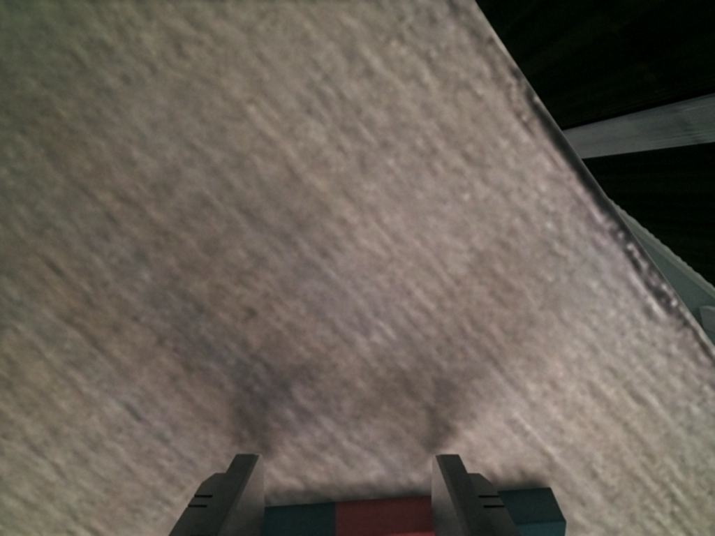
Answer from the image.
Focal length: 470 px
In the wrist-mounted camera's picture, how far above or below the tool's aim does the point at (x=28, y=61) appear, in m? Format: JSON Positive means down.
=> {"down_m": -0.117}
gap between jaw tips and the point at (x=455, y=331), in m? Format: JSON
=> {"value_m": 0.056}
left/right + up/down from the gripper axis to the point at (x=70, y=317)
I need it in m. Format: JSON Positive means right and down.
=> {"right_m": -0.081, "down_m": -0.047}
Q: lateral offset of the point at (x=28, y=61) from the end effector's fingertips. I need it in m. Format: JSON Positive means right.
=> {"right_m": -0.084}
